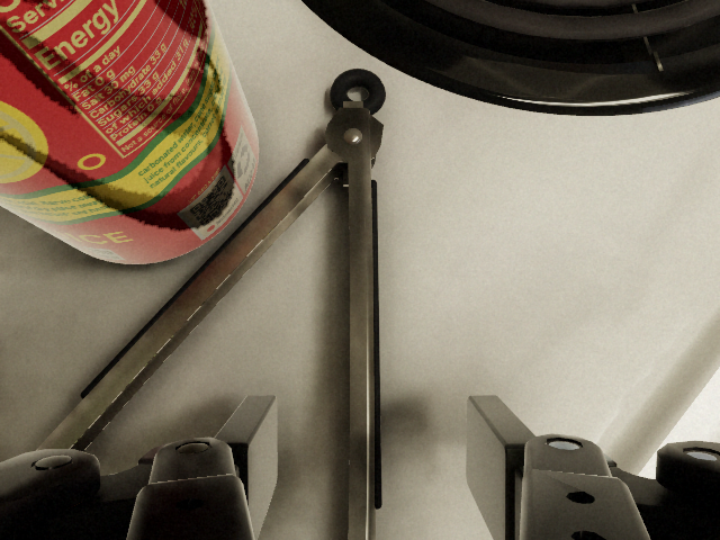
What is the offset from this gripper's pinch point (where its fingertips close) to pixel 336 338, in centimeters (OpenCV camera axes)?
(-0.9, -2.2, 2.3)

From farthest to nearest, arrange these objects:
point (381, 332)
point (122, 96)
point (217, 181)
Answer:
point (381, 332)
point (217, 181)
point (122, 96)

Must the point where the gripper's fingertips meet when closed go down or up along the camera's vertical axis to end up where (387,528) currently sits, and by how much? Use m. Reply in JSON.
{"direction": "down", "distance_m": 0.027}

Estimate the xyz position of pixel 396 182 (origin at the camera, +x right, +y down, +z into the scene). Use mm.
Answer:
(11, -27, 168)

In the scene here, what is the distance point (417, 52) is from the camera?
175 millimetres

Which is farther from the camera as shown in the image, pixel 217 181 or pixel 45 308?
pixel 45 308

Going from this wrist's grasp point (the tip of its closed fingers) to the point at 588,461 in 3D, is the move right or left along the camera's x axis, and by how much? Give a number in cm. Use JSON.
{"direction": "right", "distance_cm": 3.0}

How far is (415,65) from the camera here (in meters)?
0.17

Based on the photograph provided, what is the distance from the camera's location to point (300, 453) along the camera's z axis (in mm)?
149

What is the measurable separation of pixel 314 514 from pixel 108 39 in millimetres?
120

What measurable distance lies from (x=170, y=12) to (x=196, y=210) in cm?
5.4

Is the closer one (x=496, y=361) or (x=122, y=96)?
(x=122, y=96)

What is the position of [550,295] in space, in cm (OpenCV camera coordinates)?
(5.5, 0.7, 15.9)

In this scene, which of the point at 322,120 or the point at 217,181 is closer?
the point at 217,181

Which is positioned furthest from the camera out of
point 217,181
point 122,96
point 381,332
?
point 381,332

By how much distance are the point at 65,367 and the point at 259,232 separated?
6.8cm

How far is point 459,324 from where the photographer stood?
0.16m

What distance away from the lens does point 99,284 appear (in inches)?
6.32

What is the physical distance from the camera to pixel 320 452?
0.487 ft

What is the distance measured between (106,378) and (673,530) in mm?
121

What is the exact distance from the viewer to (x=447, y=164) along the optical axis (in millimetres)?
169

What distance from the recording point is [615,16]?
0.565 ft

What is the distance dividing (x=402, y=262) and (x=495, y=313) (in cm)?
3.1

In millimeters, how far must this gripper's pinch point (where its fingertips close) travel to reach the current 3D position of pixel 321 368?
29

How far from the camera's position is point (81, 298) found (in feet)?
0.52

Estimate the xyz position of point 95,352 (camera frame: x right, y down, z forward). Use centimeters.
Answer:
(-7.5, 2.3, 15.6)

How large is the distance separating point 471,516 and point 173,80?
0.414 ft
